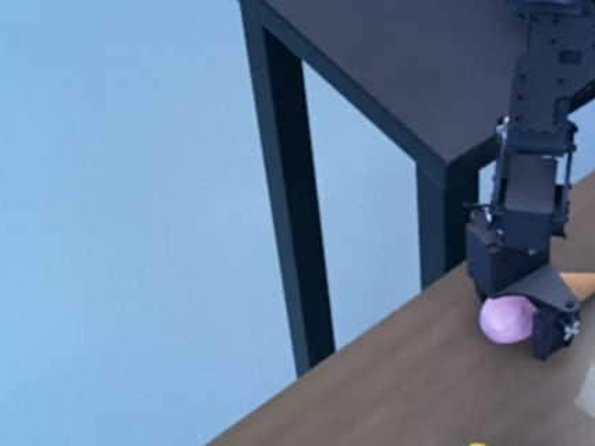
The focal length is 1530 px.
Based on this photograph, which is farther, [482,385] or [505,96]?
[505,96]

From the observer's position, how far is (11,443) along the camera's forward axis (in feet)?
6.154

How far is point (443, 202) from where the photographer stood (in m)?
1.157

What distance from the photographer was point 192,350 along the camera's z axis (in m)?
1.943

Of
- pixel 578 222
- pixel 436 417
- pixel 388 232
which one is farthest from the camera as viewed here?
pixel 388 232

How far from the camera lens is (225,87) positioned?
2.247 metres

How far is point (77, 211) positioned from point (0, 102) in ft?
0.855

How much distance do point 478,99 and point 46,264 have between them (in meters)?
1.038

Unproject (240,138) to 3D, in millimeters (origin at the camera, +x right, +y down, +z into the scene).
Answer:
(-81, -120, 2176)

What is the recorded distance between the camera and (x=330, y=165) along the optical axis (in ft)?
6.983

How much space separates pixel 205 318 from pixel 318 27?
824mm

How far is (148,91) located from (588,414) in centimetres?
138.1

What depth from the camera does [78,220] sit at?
2102 millimetres

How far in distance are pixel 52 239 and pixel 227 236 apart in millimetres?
241

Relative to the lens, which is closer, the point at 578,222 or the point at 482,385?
the point at 482,385

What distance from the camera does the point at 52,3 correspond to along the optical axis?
2.401m

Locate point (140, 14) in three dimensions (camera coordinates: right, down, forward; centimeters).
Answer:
(-24.3, -32.2, 236.6)

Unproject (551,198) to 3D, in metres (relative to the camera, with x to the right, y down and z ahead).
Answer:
(0.149, -0.014, 0.899)

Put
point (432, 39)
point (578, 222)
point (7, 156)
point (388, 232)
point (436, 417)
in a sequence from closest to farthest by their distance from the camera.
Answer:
point (436, 417) → point (578, 222) → point (432, 39) → point (388, 232) → point (7, 156)

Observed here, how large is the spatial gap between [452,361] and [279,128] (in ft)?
1.399

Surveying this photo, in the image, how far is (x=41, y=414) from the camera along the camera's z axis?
190.0 centimetres

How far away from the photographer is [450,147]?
3.659 feet
